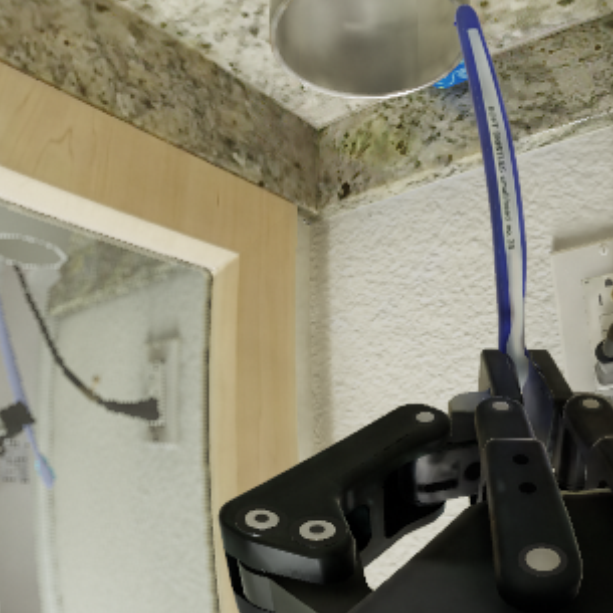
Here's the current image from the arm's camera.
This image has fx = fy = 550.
### How far back from the lens is the point at column 360, row 258? Roughly is fine.
0.41 metres

### How far from the camera would you say the toothbrush located at column 505, row 218 is? Roughly is fine.
0.15 metres

### Between the point at column 282, row 573 and the point at column 218, row 358, how much farther out is the latter? Roughly is fine.
0.26 metres

### Give an estimate of the distance between the toothbrush located at column 505, row 218 and the point at column 218, row 358. Roughly is fine.
0.23 metres

### Give me the depth of the point at column 125, row 25. Roughly is fine.
0.31 metres

### Estimate depth: the point at column 533, row 453. Roughly is fine.
0.09 metres

### What distance is the point at column 324, row 467 from the camera at? Roughly is fine.
0.10 metres

### From the camera, how far is the point at column 63, row 97? Roughly is fine.
0.27 metres

